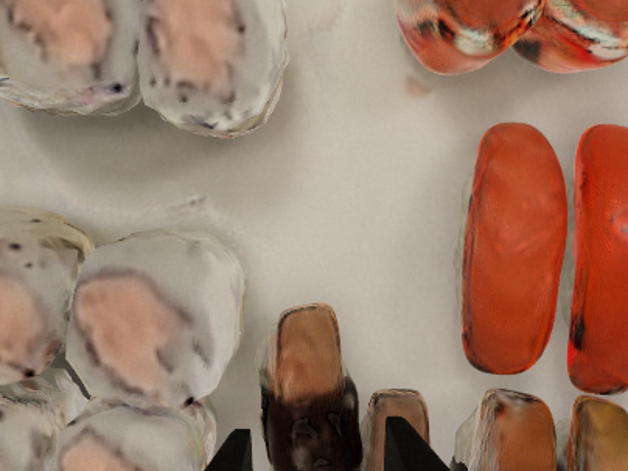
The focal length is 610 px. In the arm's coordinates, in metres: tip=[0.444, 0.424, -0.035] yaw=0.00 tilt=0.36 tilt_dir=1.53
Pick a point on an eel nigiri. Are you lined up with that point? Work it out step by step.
Eel nigiri: at (303, 397)
Where the gripper would land: (311, 372)
Gap right in the image ≈ -0.002 m
Gap up in the image ≈ -0.005 m
Image right, in the arm's axes = (cos(yaw), sin(yaw)) = (cos(0.00), sin(0.00)) = (1.000, 0.000)
Image up, in the arm's axes = (-sin(yaw), cos(yaw)) = (0.000, 1.000)
Move = gap right × image right + gap up × image up = -0.002 × (1.000, 0.000) + (-0.005) × (0.000, 1.000) = (-0.002, -0.005) m
Target = tip + move = (0.444, 0.424) + (-0.002, -0.005) = (0.442, 0.419) m
Length of the move = √((-0.002)² + (-0.005)²) = 0.005 m
Lined up (within 0.02 m)? 0.005 < 0.02, so yes
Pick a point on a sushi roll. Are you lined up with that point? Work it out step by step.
Sushi roll: at (131, 336)
Where the gripper would land: (311, 372)
Gap right in the image ≈ -0.042 m
Gap up in the image ≈ 0.013 m
Image right, in the arm's axes = (cos(yaw), sin(yaw)) = (cos(0.00), sin(0.00)) = (1.000, 0.000)
Image up, in the arm's axes = (-sin(yaw), cos(yaw)) = (0.000, 1.000)
Move = gap right × image right + gap up × image up = -0.042 × (1.000, 0.000) + 0.013 × (0.000, 1.000) = (-0.042, 0.013) m
Target = tip + move = (0.444, 0.424) + (-0.042, 0.013) = (0.402, 0.437) m
Length of the move = √((-0.042)² + 0.013²) = 0.044 m
Lined up (within 0.02 m)? 0.044 ≥ 0.02, so no
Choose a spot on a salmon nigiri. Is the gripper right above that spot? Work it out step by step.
Salmon nigiri: at (513, 307)
Where the gripper would land: (311, 372)
Gap right in the image ≈ 0.050 m
Gap up in the image ≈ 0.016 m
Image right, in the arm's axes = (cos(yaw), sin(yaw)) = (cos(0.00), sin(0.00)) = (1.000, 0.000)
Image up, in the arm's axes = (-sin(yaw), cos(yaw)) = (0.000, 1.000)
Move = gap right × image right + gap up × image up = 0.050 × (1.000, 0.000) + 0.016 × (0.000, 1.000) = (0.050, 0.016) m
Target = tip + move = (0.444, 0.424) + (0.050, 0.016) = (0.494, 0.440) m
Length of the move = √(0.050² + 0.016²) = 0.052 m
Lined up (within 0.02 m)? 0.052 ≥ 0.02, so no
